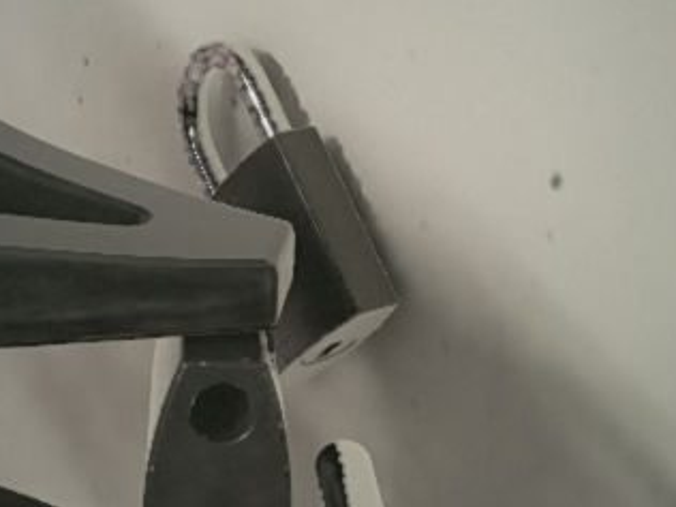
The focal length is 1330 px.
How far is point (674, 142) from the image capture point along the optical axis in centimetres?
14.4

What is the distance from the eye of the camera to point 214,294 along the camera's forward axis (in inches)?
4.47

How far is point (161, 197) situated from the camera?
0.128 meters

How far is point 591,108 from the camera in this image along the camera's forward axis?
0.153 m

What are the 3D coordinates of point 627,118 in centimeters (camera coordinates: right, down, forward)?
(3.2, -1.5, 14.9)

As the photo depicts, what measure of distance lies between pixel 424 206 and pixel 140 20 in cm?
7.9

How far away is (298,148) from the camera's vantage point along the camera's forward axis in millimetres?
188

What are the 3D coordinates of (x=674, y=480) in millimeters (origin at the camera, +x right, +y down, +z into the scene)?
(39, 26, 155)

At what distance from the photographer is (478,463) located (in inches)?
7.21

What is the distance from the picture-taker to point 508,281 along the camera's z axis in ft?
0.559

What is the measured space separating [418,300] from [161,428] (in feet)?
0.254

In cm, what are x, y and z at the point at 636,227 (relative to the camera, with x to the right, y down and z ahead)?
(3.3, -0.3, 15.1)

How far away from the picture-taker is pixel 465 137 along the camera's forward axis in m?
0.171

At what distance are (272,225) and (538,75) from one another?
4.9cm

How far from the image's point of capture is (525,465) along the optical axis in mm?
175
